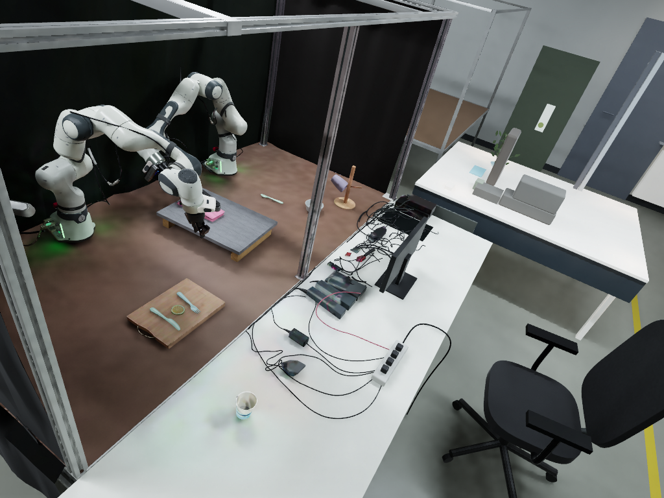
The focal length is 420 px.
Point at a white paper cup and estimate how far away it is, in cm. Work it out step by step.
Position in the image: (242, 399)
Endpoints: (246, 391), (246, 418)
Apparent size = 418 − 391 = 27 px
Physical size ≈ 9.2 cm
Distance from the camera = focal length × physical size ÷ apparent size = 420 × 9.2 ÷ 27 = 143.1 cm
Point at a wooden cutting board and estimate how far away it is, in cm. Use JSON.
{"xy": [162, 331], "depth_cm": 168.7}
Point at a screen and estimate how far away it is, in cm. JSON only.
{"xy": [397, 266], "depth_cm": 205.3}
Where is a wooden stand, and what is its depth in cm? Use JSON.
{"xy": [349, 203], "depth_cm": 283.1}
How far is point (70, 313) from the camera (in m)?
1.696
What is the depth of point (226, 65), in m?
2.714
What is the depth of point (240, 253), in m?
2.087
